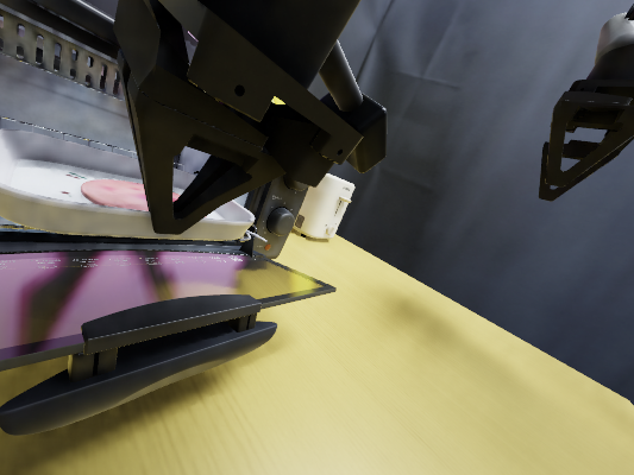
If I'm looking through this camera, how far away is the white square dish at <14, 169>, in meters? 0.132 meters
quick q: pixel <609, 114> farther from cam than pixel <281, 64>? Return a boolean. true
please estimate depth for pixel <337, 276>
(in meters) 0.442 meters
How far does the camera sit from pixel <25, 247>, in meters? 0.138 meters
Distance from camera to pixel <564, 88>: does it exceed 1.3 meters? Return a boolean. false
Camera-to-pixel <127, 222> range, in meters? 0.111 meters
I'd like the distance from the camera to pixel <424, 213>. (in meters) 1.051 meters
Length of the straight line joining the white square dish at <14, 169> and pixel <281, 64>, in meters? 0.193 meters
